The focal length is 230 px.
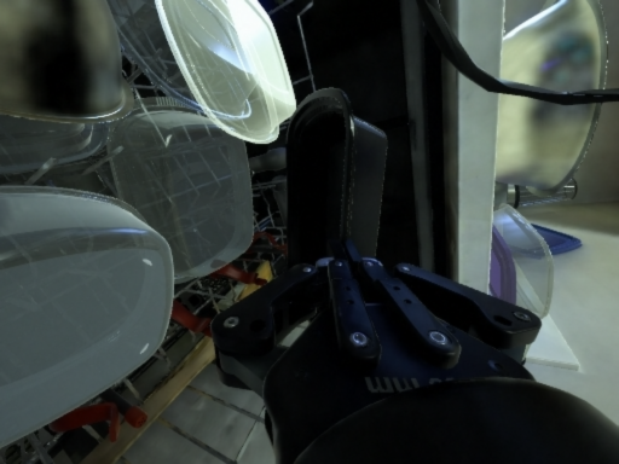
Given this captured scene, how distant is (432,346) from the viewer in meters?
0.068

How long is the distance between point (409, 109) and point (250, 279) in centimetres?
33.0

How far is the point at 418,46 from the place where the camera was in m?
0.292

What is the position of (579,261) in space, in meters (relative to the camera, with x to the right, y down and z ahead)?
(0.617, 0.068, 0.517)

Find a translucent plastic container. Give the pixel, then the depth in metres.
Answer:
(207, 38), 0.210 metres

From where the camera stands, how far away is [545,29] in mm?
275

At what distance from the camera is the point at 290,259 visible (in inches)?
12.39

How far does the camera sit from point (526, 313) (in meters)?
0.090

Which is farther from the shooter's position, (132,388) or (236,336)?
(132,388)

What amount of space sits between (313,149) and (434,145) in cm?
20.4

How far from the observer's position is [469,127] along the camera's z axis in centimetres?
26.0

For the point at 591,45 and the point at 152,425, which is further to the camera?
the point at 152,425

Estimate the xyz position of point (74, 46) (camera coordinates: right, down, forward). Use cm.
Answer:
(-14.3, -11.3, 13.7)

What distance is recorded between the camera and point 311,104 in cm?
20.3

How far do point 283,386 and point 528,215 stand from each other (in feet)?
3.306

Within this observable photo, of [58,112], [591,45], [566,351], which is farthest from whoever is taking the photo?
[566,351]

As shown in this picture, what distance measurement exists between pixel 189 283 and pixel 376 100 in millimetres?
844

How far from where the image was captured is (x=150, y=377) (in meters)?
0.512
